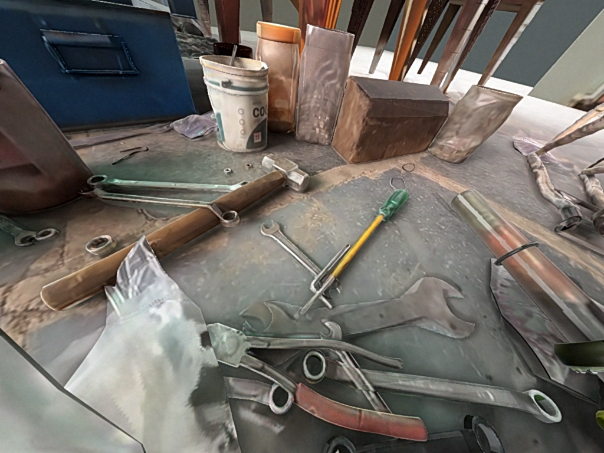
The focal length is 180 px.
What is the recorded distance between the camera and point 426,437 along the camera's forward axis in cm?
12.8

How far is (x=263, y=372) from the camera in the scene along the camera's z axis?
142mm

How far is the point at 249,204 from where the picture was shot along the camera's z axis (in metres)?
0.26

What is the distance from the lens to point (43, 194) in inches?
8.58

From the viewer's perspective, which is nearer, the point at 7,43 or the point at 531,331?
the point at 531,331

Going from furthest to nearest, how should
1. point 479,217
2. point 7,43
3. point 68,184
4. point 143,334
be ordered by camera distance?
1. point 7,43
2. point 68,184
3. point 479,217
4. point 143,334

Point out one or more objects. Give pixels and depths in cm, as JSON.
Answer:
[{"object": "flat spanner", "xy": [373, 314], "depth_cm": 19.3}, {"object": "long ring spanner", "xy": [488, 394], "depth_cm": 15.2}, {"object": "tube", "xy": [560, 294], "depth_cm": 12.7}, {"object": "brown box", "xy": [422, 110], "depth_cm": 39.1}]

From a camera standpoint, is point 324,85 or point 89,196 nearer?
point 89,196

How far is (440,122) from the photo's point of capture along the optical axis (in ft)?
1.44

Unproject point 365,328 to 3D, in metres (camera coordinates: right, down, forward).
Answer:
(0.065, 0.104, 0.183)

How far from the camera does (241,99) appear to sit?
30.8 centimetres

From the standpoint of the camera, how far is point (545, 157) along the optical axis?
57.4 cm

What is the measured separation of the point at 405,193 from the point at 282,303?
0.27 metres

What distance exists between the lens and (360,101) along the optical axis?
0.34 metres

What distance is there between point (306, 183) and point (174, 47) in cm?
37.4

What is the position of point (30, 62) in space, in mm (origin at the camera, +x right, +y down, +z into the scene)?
(-411, -249, 273)

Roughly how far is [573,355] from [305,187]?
0.30 metres

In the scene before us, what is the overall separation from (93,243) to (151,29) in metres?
0.39
